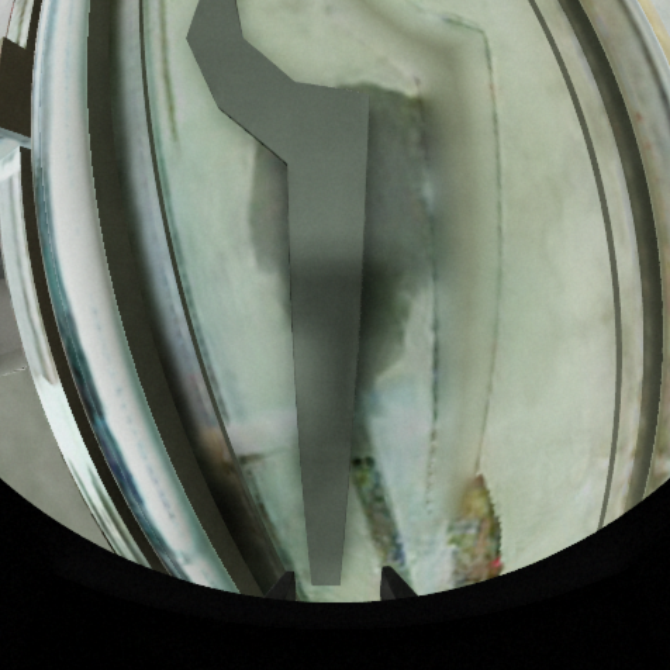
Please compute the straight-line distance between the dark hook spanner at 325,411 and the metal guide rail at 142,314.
0.083 meters
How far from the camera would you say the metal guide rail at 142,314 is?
0.130 meters
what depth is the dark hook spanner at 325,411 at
0.140 meters
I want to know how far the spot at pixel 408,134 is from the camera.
0.124 meters
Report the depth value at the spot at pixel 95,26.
0.093 meters
